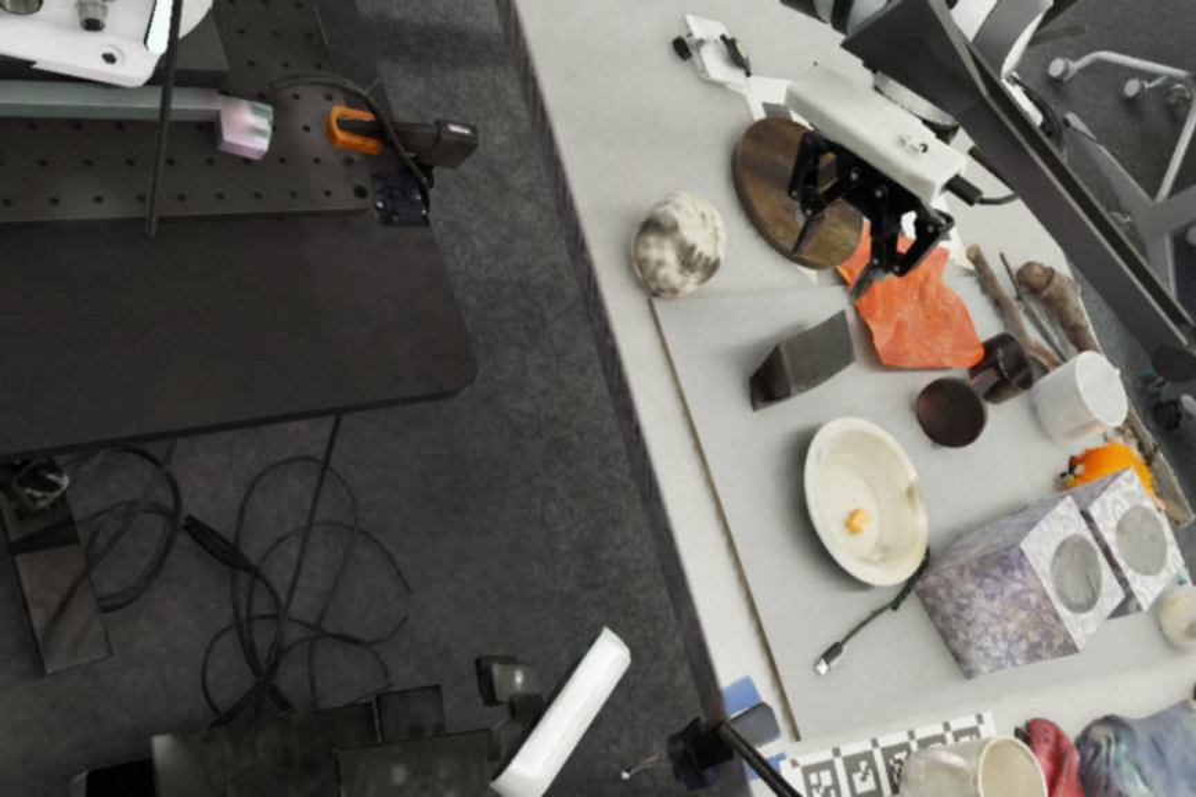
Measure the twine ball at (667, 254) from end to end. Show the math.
True span ≈ 9.0 cm
Edge pixels: (642, 280), (714, 208)
Span in pixels = √((714 − 642)² + (280 − 208)²) = 102 px
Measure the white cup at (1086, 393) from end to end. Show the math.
True span ≈ 10.7 cm
Edge pixels: (1034, 413), (1121, 381)
Span in pixels = √((1121 − 1034)² + (413 − 381)²) = 93 px
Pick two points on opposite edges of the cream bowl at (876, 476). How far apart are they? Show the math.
True span ≈ 15.5 cm
Edge pixels: (844, 418), (885, 585)
Span in pixels = √((885 − 844)² + (585 − 418)²) = 172 px
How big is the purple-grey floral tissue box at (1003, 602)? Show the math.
True span ≈ 16.8 cm
Edge pixels: (941, 637), (1100, 550)
Span in pixels = √((1100 − 941)² + (637 − 550)²) = 181 px
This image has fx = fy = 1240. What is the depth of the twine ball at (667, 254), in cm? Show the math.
Depth = focal length × true span ÷ span in pixels = 1240 × 9.0 ÷ 102 = 109.4 cm
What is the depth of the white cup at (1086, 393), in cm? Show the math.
Depth = focal length × true span ÷ span in pixels = 1240 × 10.7 ÷ 93 = 142.7 cm
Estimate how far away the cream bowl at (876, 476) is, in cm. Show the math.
Depth = focal length × true span ÷ span in pixels = 1240 × 15.5 ÷ 172 = 111.7 cm
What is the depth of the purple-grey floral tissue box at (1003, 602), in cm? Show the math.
Depth = focal length × true span ÷ span in pixels = 1240 × 16.8 ÷ 181 = 115.1 cm
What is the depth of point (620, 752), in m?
1.784
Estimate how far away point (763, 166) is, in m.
1.242
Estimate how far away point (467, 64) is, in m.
2.079
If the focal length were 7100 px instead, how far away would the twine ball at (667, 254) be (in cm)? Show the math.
Depth = focal length × true span ÷ span in pixels = 7100 × 9.0 ÷ 102 = 626.5 cm
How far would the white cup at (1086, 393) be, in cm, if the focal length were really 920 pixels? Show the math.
Depth = focal length × true span ÷ span in pixels = 920 × 10.7 ÷ 93 = 105.8 cm
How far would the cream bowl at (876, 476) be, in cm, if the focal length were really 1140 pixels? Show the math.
Depth = focal length × true span ÷ span in pixels = 1140 × 15.5 ÷ 172 = 102.7 cm
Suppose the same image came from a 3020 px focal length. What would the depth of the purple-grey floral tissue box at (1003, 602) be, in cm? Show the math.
Depth = focal length × true span ÷ span in pixels = 3020 × 16.8 ÷ 181 = 280.3 cm
